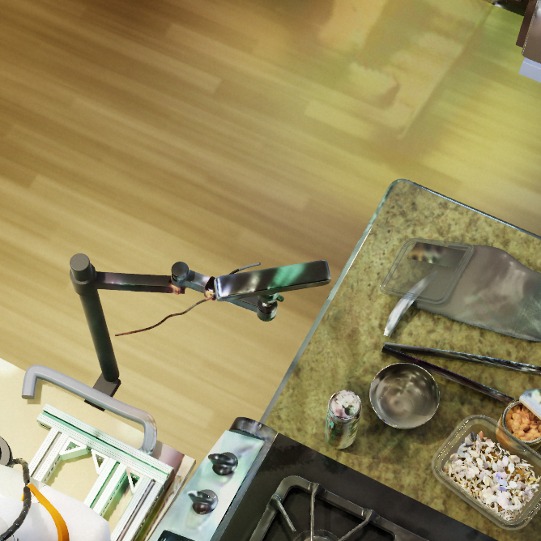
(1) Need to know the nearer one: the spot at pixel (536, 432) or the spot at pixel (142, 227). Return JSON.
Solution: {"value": "spot at pixel (536, 432)"}
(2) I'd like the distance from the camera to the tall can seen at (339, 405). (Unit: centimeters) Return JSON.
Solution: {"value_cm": 209}
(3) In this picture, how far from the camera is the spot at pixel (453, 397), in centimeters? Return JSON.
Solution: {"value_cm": 226}
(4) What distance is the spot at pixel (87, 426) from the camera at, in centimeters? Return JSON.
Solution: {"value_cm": 229}
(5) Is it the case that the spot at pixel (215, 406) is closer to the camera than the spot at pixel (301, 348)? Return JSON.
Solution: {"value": false}
